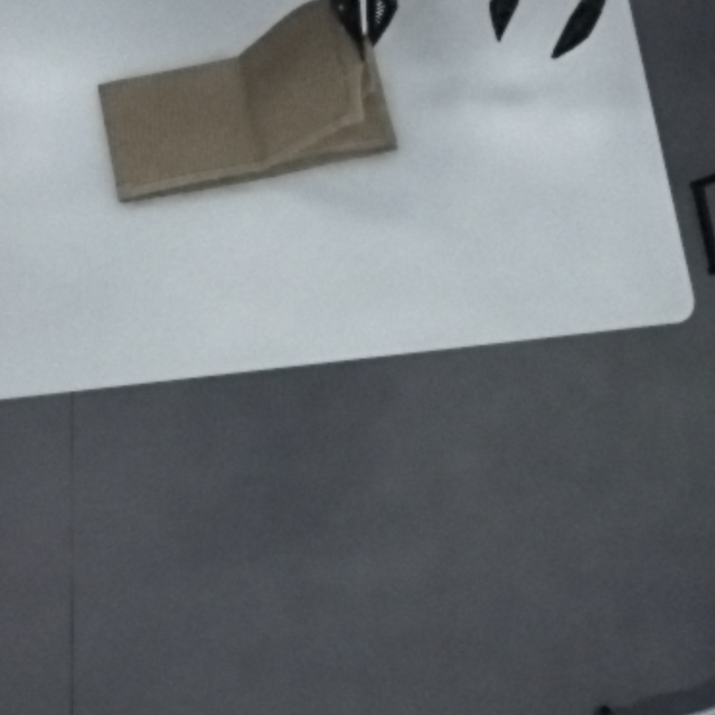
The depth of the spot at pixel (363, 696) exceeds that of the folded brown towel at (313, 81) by 1.0m.
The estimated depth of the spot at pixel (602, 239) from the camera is 0.8m.
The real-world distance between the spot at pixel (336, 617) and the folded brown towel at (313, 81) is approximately 1.4m.
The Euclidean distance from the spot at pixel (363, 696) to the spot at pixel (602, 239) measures 1.4m.
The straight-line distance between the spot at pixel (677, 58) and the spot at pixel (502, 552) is 1.8m.
